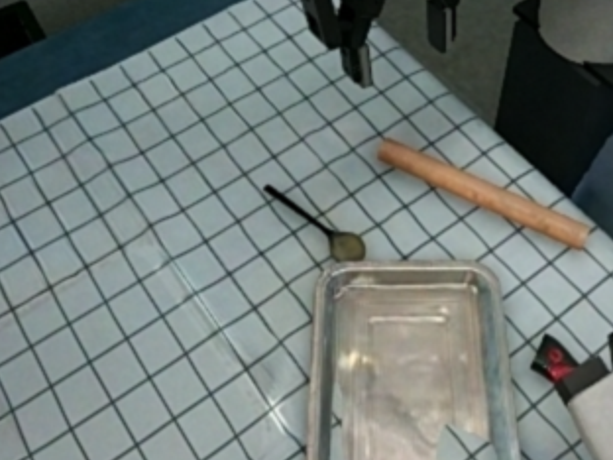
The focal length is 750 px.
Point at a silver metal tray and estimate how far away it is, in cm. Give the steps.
Location: (425, 345)
Edge pixels: (308, 405), (514, 400)
Size in the image = √((514 − 308)² + (405 − 400)²) = 206 px
Real size ≈ 18.1 cm
Depth = focal length × real size / size in the image = 750 × 18.1 / 206 = 65.9 cm
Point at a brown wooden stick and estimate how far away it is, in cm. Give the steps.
Location: (474, 189)
Edge pixels: (381, 146), (585, 239)
Size in the image = √((585 − 381)² + (239 − 146)²) = 224 px
Real size ≈ 23.4 cm
Depth = focal length × real size / size in the image = 750 × 23.4 / 224 = 78.3 cm
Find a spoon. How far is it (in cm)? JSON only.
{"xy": [344, 244], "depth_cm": 75.5}
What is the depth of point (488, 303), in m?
0.725
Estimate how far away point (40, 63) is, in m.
0.910
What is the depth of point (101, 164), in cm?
81.9
